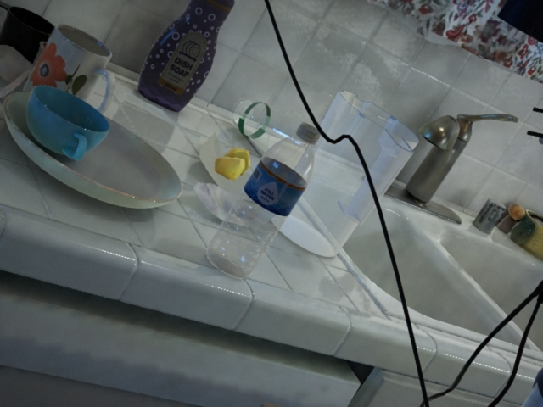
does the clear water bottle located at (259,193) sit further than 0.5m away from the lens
yep
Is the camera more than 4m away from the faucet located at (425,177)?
nope
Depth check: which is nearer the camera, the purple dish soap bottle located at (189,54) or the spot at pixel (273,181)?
the spot at pixel (273,181)
